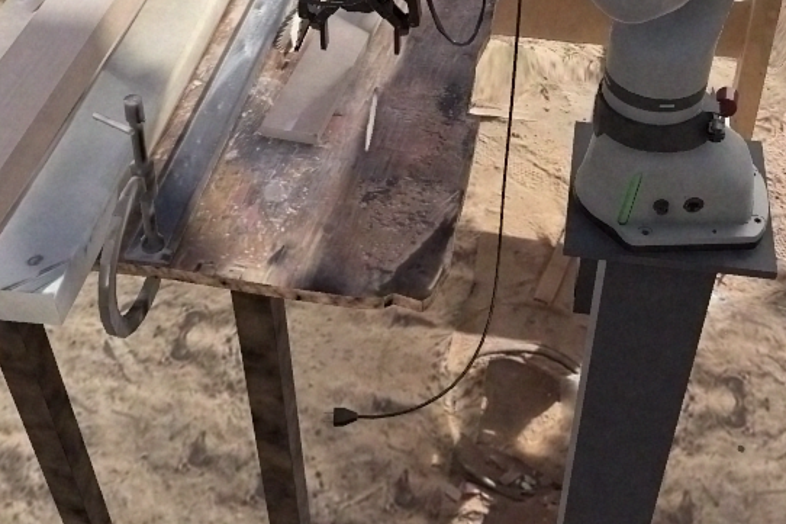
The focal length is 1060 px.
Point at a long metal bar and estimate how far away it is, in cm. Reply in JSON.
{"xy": [212, 115], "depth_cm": 131.2}
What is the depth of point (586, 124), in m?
1.349
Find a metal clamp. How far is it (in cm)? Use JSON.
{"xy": [144, 180], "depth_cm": 106.4}
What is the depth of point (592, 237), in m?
1.194
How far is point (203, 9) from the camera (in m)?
1.413
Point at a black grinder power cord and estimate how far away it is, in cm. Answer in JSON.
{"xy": [347, 414], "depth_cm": 198.3}
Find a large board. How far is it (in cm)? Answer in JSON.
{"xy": [48, 235], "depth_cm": 108.6}
